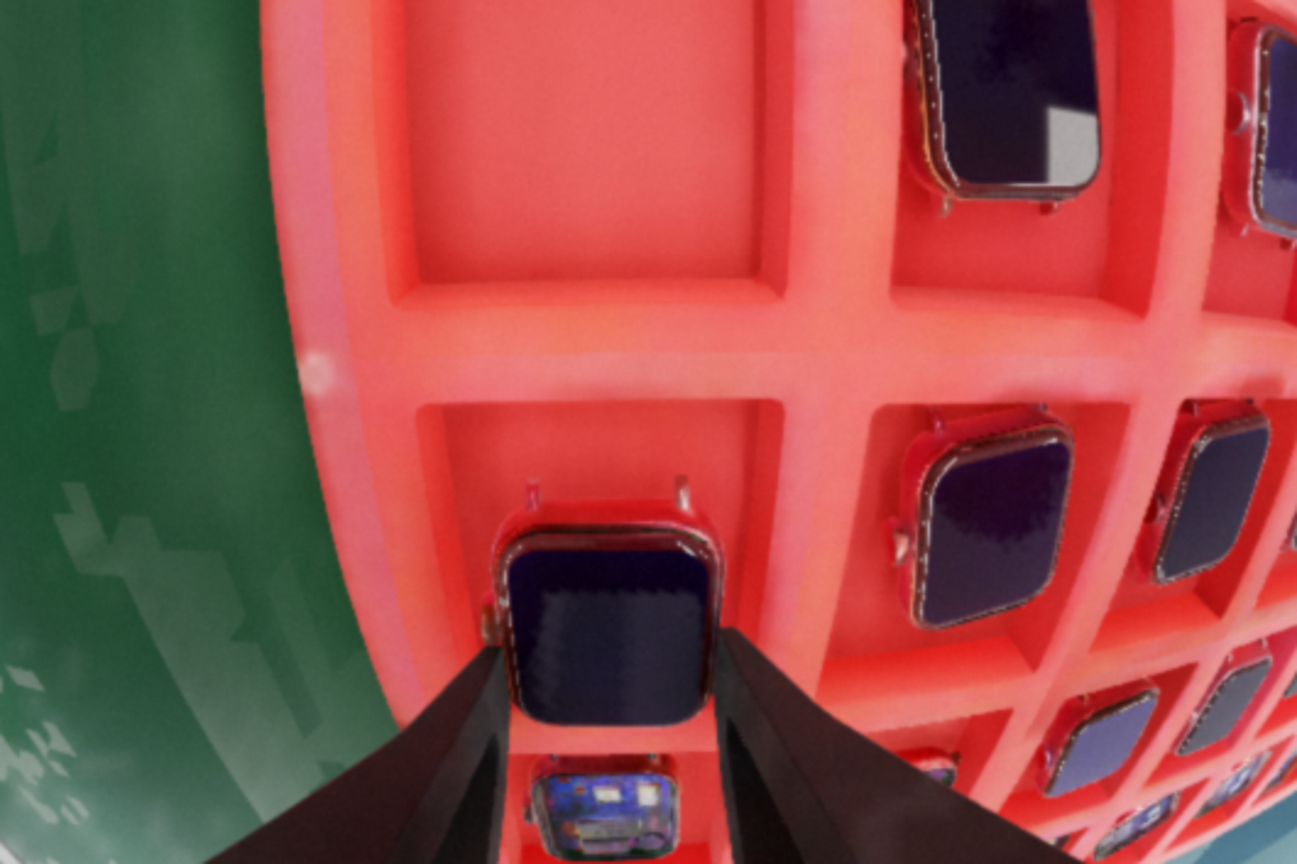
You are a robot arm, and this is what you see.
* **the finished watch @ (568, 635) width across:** 0.04 m
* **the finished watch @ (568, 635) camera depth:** 0.10 m
